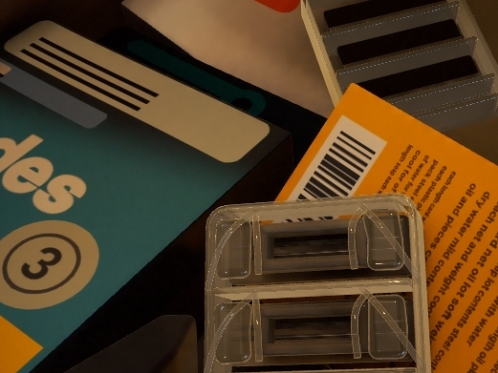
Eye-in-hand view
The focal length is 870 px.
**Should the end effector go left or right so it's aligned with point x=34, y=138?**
Left, no doubt.

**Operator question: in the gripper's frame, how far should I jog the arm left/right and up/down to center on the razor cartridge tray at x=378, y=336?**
You'd move 0.2 cm right and 1.4 cm down.

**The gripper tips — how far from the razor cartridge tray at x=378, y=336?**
3.5 cm away.

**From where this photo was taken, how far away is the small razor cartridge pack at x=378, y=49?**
Approximately 23.3 cm.

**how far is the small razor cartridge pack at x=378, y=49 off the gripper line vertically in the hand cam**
About 1.9 cm up.

